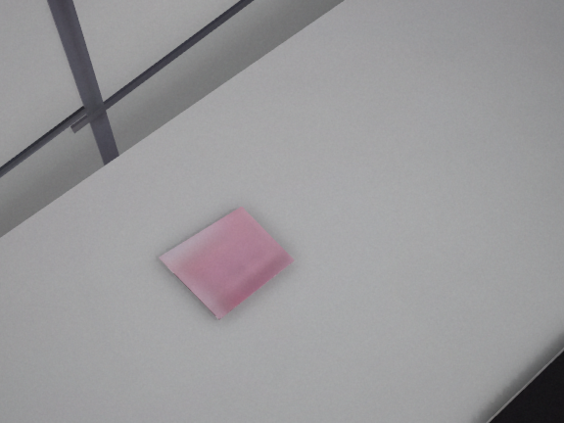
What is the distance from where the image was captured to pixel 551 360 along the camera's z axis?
2.305 ft

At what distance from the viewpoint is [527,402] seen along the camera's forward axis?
697 mm

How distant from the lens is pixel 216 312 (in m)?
0.709

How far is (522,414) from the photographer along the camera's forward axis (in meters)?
0.696

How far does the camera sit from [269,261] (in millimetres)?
716

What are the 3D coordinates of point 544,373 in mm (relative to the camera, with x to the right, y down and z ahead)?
(125, 77, 700)

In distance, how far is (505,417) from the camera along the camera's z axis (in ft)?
2.281

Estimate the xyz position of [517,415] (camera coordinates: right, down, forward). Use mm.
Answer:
(111, 96, 695)

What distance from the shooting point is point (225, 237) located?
2.355 feet

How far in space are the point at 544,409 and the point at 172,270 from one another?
189mm

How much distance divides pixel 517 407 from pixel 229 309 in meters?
0.144

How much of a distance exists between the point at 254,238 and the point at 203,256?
2.6cm

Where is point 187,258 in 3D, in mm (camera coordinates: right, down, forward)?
(-46, 23, 715)

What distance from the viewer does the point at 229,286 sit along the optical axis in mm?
712

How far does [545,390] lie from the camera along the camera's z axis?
2.292 ft

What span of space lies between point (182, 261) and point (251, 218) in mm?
40

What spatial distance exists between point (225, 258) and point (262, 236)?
0.83 inches
